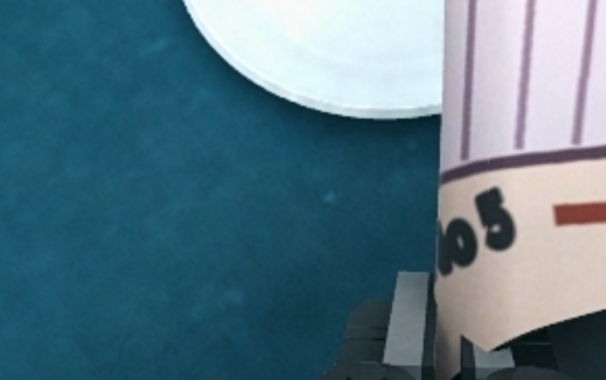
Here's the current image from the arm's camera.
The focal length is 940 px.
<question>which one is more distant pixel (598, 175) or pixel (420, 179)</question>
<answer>Pixel (420, 179).</answer>
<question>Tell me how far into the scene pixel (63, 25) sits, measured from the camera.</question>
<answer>18.3 inches.</answer>
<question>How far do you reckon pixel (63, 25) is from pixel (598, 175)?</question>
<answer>14.8 inches.</answer>
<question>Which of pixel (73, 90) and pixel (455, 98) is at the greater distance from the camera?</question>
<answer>Pixel (73, 90).</answer>
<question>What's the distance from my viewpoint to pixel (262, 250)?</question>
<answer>16.2 inches.</answer>
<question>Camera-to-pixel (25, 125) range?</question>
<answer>17.4 inches.</answer>
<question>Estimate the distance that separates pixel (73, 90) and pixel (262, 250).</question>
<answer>4.8 inches.</answer>
